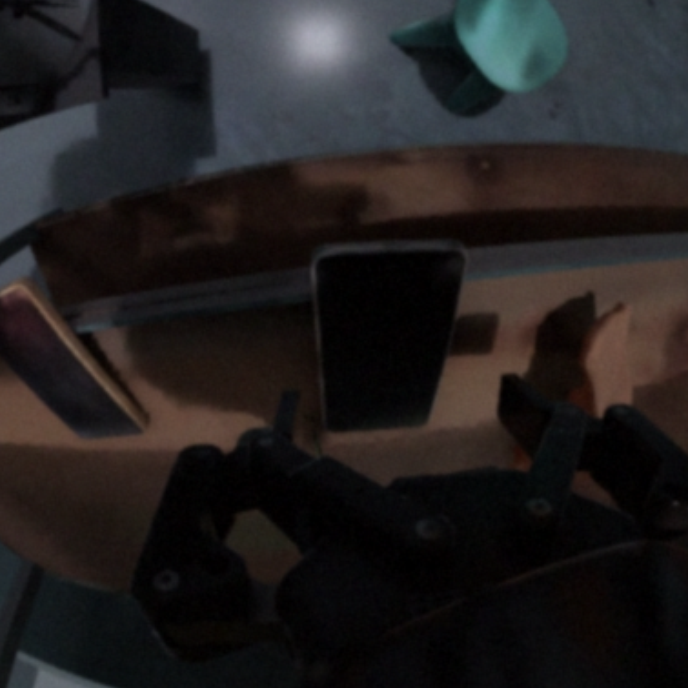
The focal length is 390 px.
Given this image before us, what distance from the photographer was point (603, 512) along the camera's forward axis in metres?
0.072

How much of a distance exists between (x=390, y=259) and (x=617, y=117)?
3.233ft

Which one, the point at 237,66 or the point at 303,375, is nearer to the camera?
the point at 303,375

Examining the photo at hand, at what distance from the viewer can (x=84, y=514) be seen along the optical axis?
358mm

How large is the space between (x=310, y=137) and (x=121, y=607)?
1.078 m

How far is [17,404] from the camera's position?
0.830 feet

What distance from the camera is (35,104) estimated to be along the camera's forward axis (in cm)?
20.0

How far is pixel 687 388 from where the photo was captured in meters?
0.299

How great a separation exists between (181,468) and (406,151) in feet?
2.201

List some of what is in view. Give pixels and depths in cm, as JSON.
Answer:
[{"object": "black phone", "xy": [386, 368], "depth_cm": 22.0}]

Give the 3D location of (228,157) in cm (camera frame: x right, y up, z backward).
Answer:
(-23.6, 38.7, -71.3)

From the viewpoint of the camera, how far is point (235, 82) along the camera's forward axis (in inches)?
24.53

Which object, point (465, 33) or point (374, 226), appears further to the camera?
point (374, 226)

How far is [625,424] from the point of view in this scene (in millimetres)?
100

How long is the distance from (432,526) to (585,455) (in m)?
0.077

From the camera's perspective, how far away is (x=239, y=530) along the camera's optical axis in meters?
0.364

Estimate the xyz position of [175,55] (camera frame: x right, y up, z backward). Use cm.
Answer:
(-26.6, 47.0, -46.4)

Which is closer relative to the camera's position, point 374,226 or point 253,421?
point 253,421
